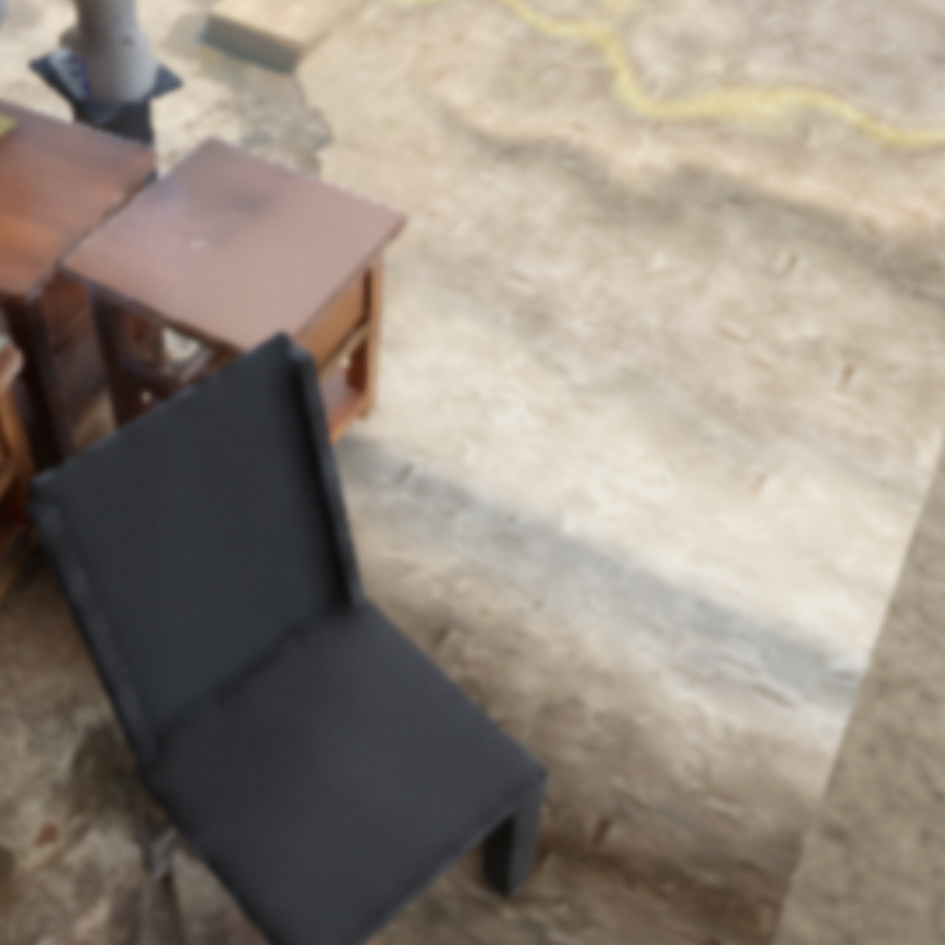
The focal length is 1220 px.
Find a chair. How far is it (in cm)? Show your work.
Pixel: (341, 817)
Endpoints: (122, 425), (398, 915)
Size in the image = √((398 − 122)² + (915 − 425)²) = 562 px
Real size ≈ 62.4 cm
Depth = focal length × real size / size in the image = 1220 × 62.4 / 562 = 135.5 cm
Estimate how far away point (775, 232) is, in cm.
267.6
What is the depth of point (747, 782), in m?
1.89
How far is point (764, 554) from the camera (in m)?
2.15
